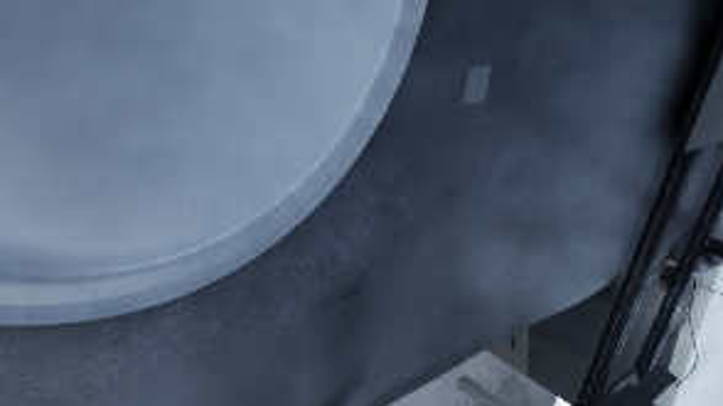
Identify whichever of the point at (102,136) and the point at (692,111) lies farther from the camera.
The point at (692,111) sits farther back.
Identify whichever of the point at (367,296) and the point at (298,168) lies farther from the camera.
The point at (367,296) sits farther back.
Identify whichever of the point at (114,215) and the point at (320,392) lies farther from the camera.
The point at (320,392) sits farther back.
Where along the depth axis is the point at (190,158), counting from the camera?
Maybe 21.6 centimeters.
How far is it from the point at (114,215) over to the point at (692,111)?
Roughly 49.5 centimeters.
